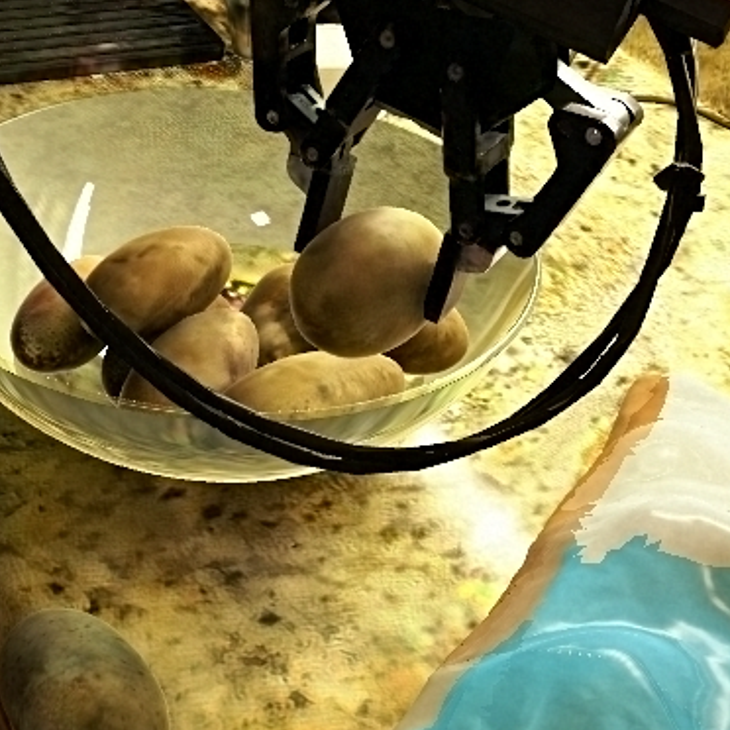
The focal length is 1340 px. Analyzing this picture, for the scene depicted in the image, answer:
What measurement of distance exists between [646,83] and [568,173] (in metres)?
0.667

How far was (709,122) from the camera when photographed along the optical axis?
1015 millimetres

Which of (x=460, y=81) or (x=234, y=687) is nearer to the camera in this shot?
(x=460, y=81)

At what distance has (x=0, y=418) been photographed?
651mm

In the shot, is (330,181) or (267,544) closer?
(330,181)

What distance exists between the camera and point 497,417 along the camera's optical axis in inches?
27.19

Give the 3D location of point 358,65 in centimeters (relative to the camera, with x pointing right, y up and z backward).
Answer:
(-0.2, 9.9, -45.0)

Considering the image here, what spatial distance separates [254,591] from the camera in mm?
572

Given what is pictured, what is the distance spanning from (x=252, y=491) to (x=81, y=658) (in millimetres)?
166

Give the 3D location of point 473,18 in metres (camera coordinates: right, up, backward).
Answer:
(0.034, 0.109, -0.429)

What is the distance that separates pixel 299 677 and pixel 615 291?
363mm

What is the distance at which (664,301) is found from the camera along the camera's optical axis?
31.49 inches

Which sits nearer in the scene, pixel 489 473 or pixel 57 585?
pixel 57 585

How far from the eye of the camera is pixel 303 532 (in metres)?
0.606

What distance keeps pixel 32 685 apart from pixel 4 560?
0.377 feet

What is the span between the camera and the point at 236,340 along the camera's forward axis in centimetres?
60.1

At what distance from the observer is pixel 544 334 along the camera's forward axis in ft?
2.487
